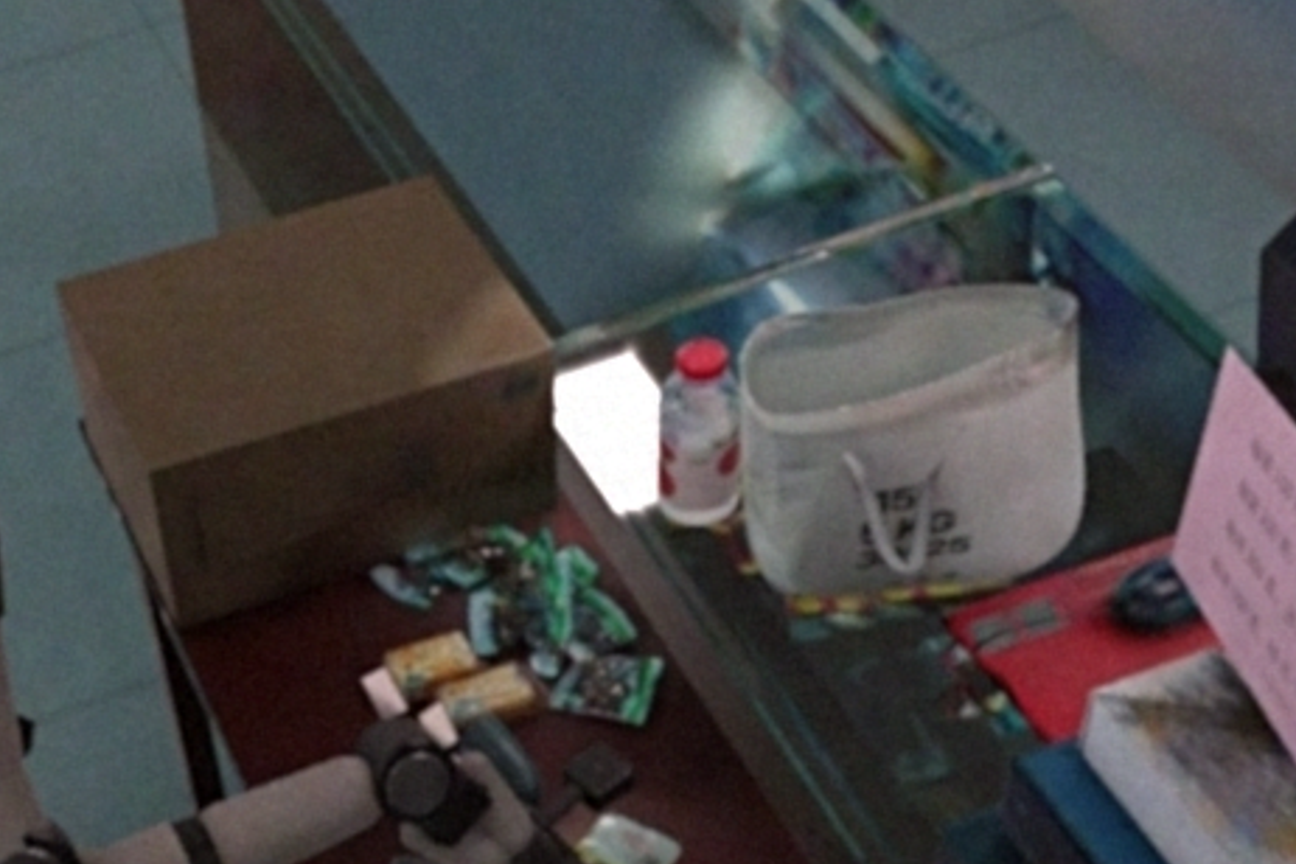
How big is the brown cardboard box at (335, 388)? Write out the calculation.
Physical size ≈ 45.7 cm
Edges: (98, 460), (541, 327)
Apparent size = √((541 − 98)² + (460 − 327)²) = 463 px
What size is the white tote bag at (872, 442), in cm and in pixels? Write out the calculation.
Physical size ≈ 27.9 cm
Edges: (740, 451), (1079, 429)
Apparent size = √((1079 − 740)² + (451 − 429)²) = 340 px
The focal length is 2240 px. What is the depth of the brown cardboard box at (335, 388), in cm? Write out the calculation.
Depth = focal length × physical size ÷ apparent size = 2240 × 45.7 ÷ 463 = 221.1 cm
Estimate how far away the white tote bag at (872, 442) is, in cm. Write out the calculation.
Depth = focal length × physical size ÷ apparent size = 2240 × 27.9 ÷ 340 = 183.8 cm
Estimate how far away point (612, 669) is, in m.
2.040
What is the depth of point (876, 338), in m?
1.852
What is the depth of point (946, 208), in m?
2.272
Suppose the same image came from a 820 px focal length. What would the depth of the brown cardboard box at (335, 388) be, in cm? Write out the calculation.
Depth = focal length × physical size ÷ apparent size = 820 × 45.7 ÷ 463 = 80.9 cm
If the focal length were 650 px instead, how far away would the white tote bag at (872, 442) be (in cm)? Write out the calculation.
Depth = focal length × physical size ÷ apparent size = 650 × 27.9 ÷ 340 = 53.3 cm
